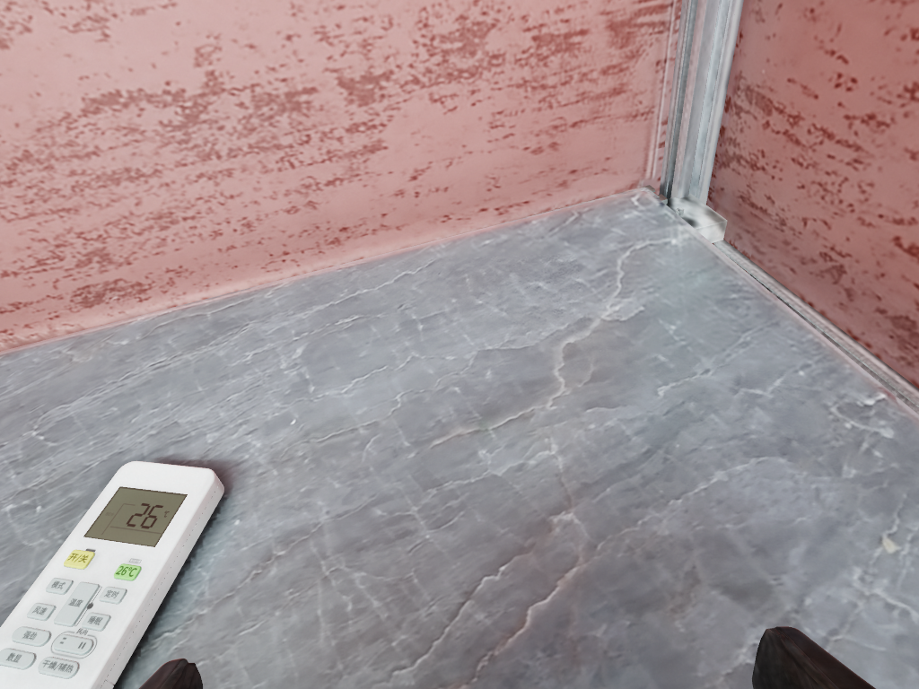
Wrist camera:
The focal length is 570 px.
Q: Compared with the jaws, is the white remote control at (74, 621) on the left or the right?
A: Measured against the claw, the white remote control at (74, 621) lies left.
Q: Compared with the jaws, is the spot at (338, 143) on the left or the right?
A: Measured against the claw, the spot at (338, 143) lies left.
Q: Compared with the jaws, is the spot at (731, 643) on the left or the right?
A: Measured against the claw, the spot at (731, 643) lies right.
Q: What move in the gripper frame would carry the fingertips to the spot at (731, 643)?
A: The hand-frame displacement from the fingertips to the spot at (731, 643) is 9.7cm right, 9.5cm down and 8.1cm forward.
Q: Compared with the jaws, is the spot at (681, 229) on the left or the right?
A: Measured against the claw, the spot at (681, 229) lies right.
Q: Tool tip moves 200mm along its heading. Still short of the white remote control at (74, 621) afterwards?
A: no
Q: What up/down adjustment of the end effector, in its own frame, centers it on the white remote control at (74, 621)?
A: In the end effector's frame, the vertical correction needed to align with the white remote control at (74, 621) is 10.1cm down.
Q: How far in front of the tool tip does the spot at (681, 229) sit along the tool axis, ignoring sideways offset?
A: The spot at (681, 229) lies ahead of the gripper tips, along the gripper axis, by 34.4cm.
